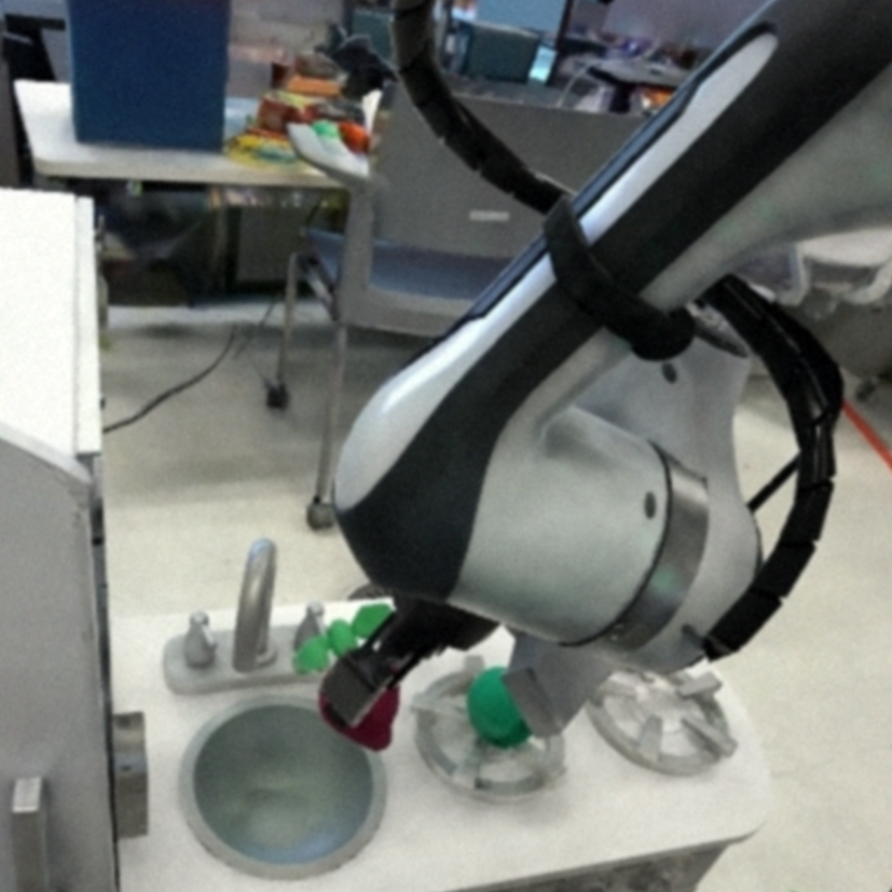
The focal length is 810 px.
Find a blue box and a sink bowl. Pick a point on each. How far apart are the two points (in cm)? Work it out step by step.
Blue box: pixel (129, 71), depth ≈ 144.2 cm
Sink bowl: pixel (317, 780), depth ≈ 70.0 cm
Offset across the image ≈ 108.4 cm
Depth offset = 144.2 - 70.0 = 74.2 cm
Straight-line distance = √(offset across the image² + depth offset²) = √(108.4² + 74.2²) = 131.4 cm
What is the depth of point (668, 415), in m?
0.337
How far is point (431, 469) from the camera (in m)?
0.281
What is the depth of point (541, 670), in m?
0.424
